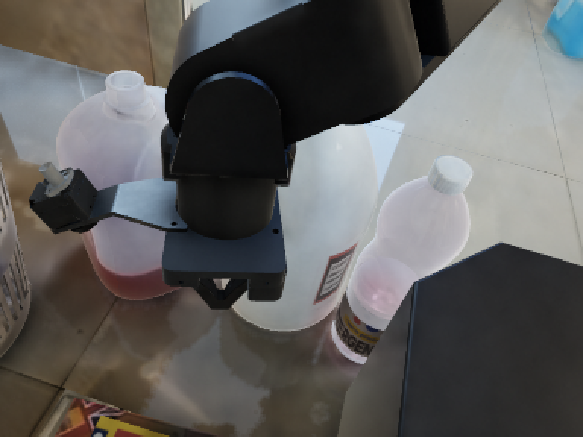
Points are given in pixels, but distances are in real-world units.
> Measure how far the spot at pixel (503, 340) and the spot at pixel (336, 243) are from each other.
~17.1 cm
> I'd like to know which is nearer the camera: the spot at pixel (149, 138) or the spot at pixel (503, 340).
the spot at pixel (503, 340)
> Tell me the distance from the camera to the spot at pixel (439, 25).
~20.4 cm
